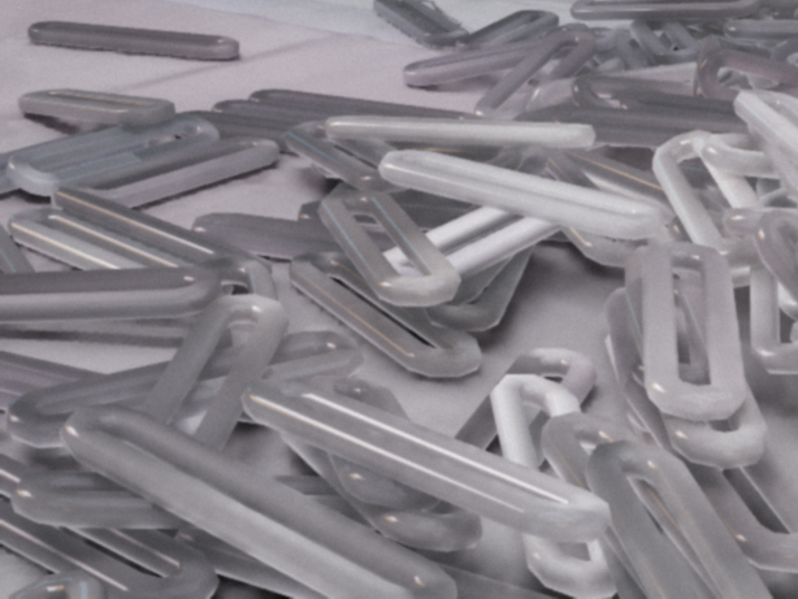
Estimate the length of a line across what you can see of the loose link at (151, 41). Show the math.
Physical size ≈ 5.9 cm
Edge pixels: (27, 30), (238, 49)
Apparent size = √((238 − 27)² + (49 − 30)²) = 212 px
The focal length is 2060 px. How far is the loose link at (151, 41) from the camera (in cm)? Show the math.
Depth = focal length × physical size ÷ apparent size = 2060 × 5.9 ÷ 212 = 57.3 cm
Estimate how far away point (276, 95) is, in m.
0.502
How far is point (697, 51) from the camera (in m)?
0.546
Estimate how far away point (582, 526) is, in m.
0.240
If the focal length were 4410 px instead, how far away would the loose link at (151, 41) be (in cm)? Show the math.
Depth = focal length × physical size ÷ apparent size = 4410 × 5.9 ÷ 212 = 122.7 cm
